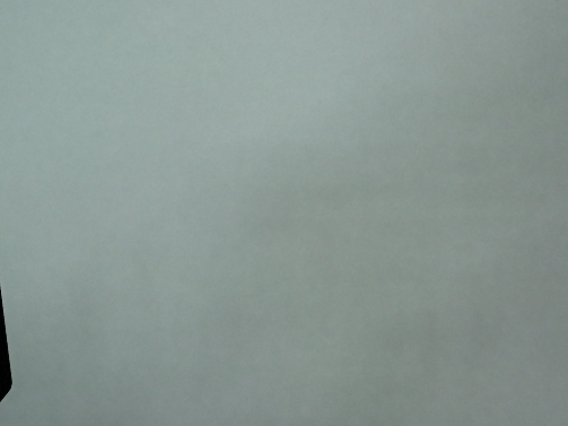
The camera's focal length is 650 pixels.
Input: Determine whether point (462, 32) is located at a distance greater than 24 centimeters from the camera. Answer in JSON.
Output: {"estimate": false}
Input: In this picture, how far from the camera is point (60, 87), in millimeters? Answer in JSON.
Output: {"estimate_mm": 157}
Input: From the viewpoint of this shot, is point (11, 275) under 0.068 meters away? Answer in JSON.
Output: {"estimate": false}
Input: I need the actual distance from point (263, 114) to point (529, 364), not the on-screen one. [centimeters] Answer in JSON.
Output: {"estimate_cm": 9.7}
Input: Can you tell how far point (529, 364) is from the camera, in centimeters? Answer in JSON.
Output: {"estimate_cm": 17.2}
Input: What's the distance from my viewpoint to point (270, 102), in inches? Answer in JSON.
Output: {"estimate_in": 6.2}
